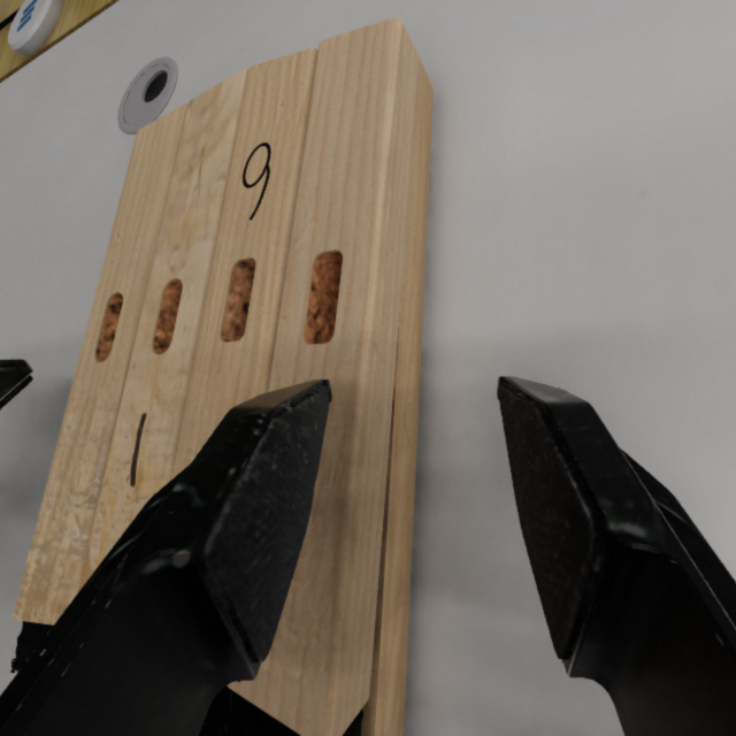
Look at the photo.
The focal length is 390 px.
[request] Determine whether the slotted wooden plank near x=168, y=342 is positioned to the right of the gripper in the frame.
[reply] no
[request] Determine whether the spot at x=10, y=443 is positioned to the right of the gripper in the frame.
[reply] no
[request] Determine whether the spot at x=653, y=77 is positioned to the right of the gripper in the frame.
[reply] yes
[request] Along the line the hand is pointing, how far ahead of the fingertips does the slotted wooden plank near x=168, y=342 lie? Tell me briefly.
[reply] Something like 6 centimeters.
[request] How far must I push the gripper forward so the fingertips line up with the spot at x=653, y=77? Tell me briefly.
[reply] Close to 9 centimeters.
